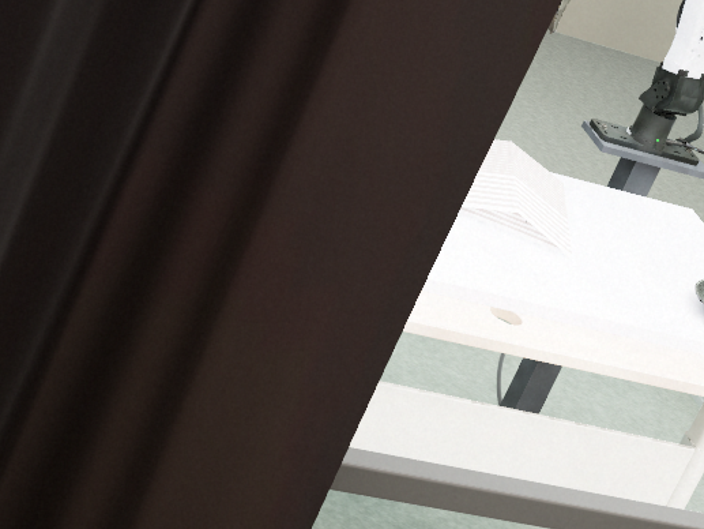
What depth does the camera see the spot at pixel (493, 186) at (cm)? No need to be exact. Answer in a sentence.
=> I'd estimate 397 cm.
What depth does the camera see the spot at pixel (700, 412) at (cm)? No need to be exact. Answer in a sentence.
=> I'd estimate 407 cm.
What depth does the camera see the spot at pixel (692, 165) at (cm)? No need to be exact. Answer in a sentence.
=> I'd estimate 447 cm.
